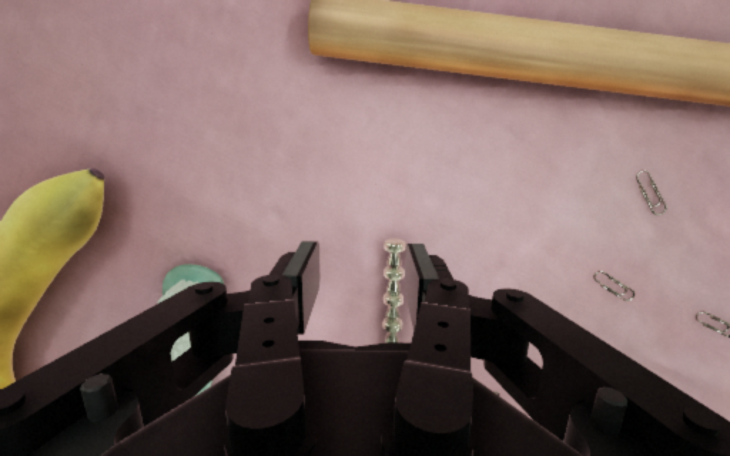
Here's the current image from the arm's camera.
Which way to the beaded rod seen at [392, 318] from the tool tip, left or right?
right
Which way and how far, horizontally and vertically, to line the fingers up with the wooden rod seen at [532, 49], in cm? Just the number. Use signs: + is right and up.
[7.2, 8.8]
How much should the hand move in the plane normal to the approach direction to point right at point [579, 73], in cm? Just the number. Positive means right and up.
[9.5, 7.8]
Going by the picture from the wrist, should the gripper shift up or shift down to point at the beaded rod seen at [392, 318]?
down
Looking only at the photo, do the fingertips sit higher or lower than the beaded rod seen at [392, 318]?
higher
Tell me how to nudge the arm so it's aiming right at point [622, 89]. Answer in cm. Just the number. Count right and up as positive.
[11.8, 7.2]
